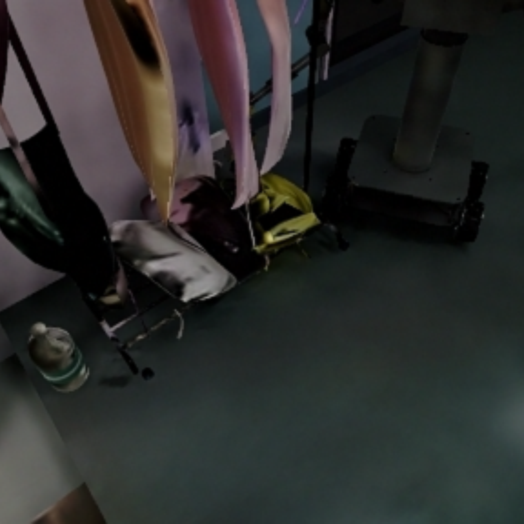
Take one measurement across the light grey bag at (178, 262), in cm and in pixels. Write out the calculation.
Real size: about 45.5 cm
Endpoints: (120, 221), (221, 292)
Size in pixels = sqrt((221 - 120)^2 + (292 - 221)^2) = 123 px
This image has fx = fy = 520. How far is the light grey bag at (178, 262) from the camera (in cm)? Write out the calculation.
Distance from the camera = focal length * real size / size in pixels = 520 * 45.5 / 123 = 192.4 cm
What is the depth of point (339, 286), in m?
2.186
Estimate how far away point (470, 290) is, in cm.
214.5
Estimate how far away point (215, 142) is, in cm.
272.1
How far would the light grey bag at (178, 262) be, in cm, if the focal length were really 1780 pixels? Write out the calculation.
Distance from the camera = focal length * real size / size in pixels = 1780 * 45.5 / 123 = 658.5 cm
